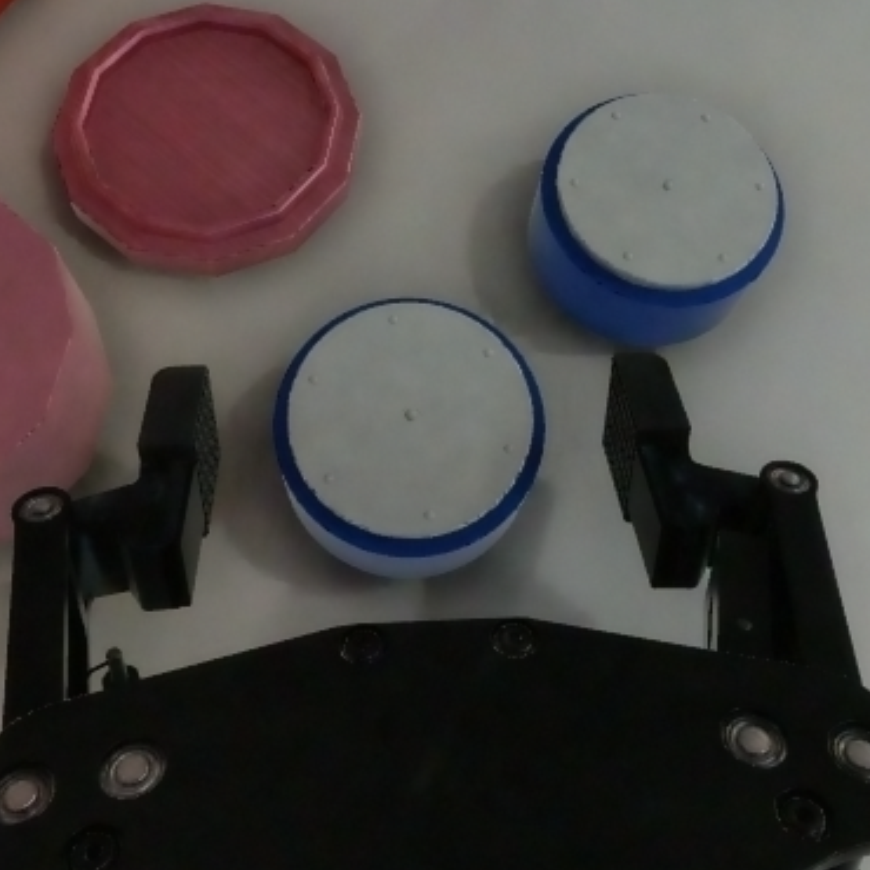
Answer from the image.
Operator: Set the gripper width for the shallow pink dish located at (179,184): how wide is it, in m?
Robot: 0.058
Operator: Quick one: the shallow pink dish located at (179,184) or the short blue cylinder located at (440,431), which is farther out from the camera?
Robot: shallow pink dish
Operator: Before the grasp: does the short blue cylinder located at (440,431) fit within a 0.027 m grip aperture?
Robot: No
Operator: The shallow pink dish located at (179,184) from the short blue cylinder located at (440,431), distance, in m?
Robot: 0.074
